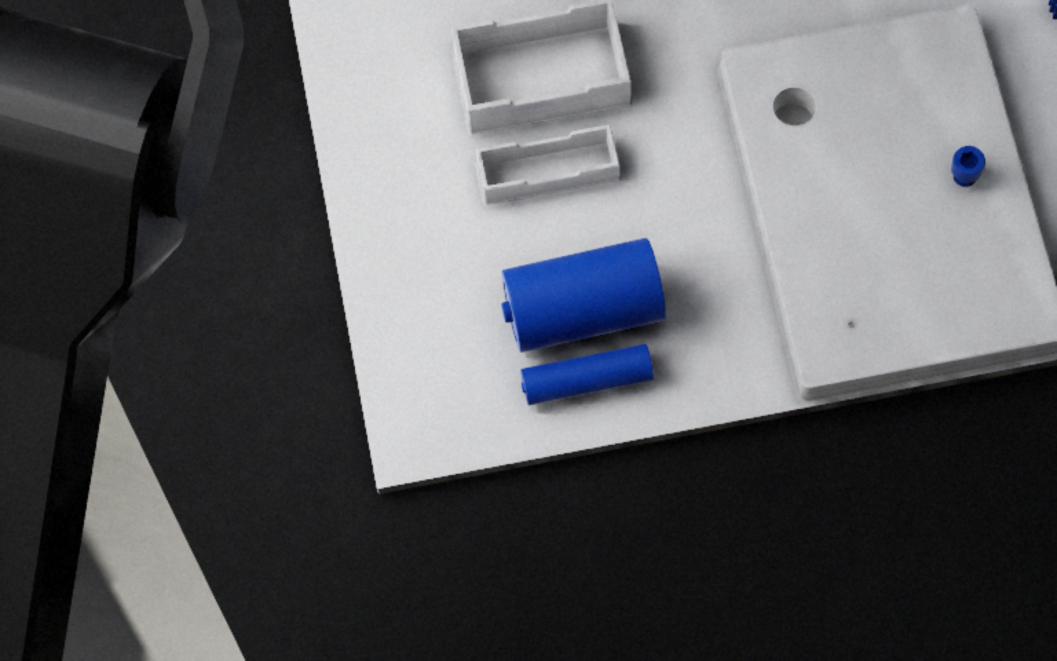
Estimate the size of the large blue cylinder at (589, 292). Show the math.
Actual size: about 6.2 cm
Endpoints: (502, 313), (660, 277)
Size in the image = sqrt((660 - 502)^2 + (313 - 277)^2) = 162 px
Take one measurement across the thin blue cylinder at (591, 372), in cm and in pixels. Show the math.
Actual size: about 5.1 cm
Endpoints: (521, 387), (650, 361)
Size in the image = sqrt((650 - 521)^2 + (387 - 361)^2) = 132 px
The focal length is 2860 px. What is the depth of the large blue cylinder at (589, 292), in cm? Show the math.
Distance = focal length * actual size / size in the image = 2860 * 6.2 / 162 = 109.5 cm
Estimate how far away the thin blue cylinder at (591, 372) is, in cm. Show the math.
Distance = focal length * actual size / size in the image = 2860 * 5.1 / 132 = 110.5 cm
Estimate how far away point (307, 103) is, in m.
1.168
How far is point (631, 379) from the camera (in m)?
1.098
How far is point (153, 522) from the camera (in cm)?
158.7
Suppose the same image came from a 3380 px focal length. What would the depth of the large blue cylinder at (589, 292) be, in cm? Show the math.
Distance = focal length * actual size / size in the image = 3380 * 6.2 / 162 = 129.4 cm
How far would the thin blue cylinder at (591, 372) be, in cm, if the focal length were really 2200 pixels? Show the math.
Distance = focal length * actual size / size in the image = 2200 * 5.1 / 132 = 85.0 cm
